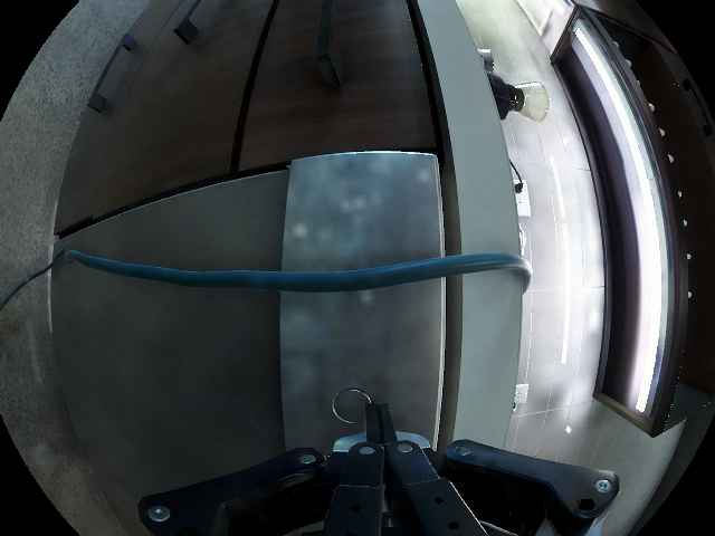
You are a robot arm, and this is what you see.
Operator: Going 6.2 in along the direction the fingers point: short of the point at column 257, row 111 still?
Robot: No
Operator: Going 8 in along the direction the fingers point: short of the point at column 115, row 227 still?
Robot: No
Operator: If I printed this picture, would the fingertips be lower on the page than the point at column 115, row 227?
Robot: Yes.
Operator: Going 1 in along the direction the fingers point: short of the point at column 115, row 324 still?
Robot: Yes
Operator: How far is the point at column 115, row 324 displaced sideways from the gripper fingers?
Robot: Should be 26.6 cm left.
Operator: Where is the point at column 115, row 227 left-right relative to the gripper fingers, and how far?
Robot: Best guess: 28.4 cm left.
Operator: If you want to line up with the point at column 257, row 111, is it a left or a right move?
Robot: For the point at column 257, row 111, it's left.
